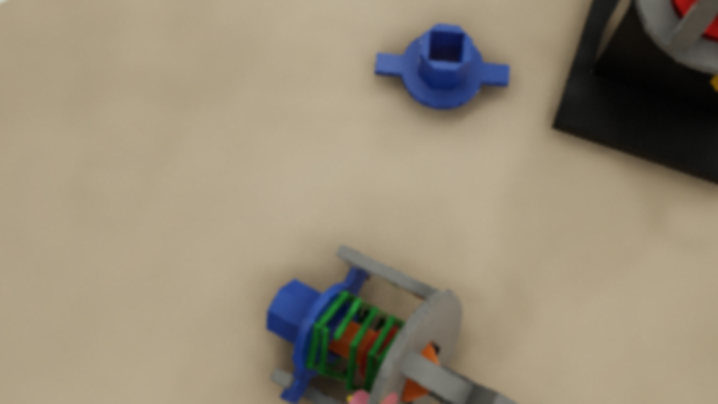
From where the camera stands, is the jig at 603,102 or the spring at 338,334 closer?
the spring
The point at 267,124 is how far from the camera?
0.356 m
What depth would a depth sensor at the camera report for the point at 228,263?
0.336 m
